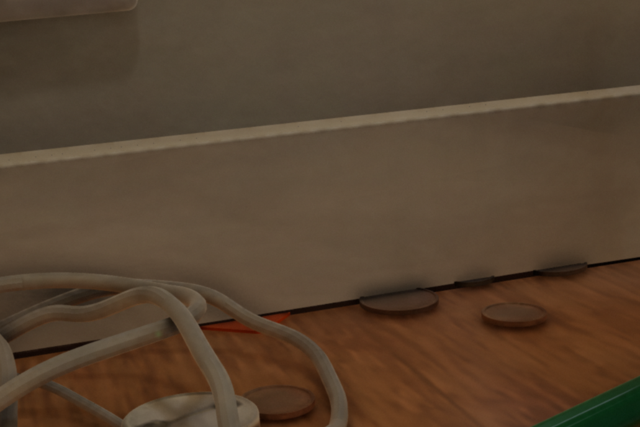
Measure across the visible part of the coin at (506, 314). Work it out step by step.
Actual span ≈ 1.9 cm
Endpoints: (481, 314), (546, 314)
Apparent span = 546 - 481 = 65 px
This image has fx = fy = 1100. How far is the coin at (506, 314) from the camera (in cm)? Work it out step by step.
Distance from the camera = focal length · actual span / apparent span = 1100 · 1.9 / 65 = 32.2 cm
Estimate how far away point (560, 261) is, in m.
0.373
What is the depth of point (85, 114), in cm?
32.7
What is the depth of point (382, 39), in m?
0.348
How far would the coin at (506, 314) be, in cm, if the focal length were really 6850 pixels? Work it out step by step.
Distance from the camera = focal length · actual span / apparent span = 6850 · 1.9 / 65 = 200.2 cm
